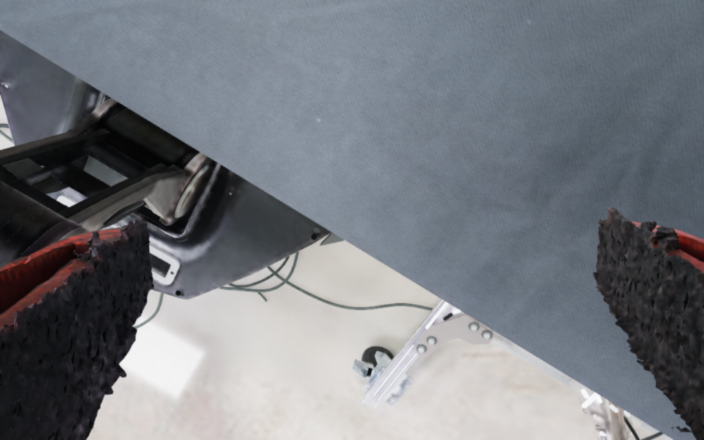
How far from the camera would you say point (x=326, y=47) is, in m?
0.229 metres
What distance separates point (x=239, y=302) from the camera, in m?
1.493 metres
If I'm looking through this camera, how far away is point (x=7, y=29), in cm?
25.4 centimetres
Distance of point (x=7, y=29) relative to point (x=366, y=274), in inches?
45.3 inches
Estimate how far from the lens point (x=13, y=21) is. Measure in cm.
25.1 centimetres
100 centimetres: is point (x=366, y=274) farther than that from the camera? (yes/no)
yes
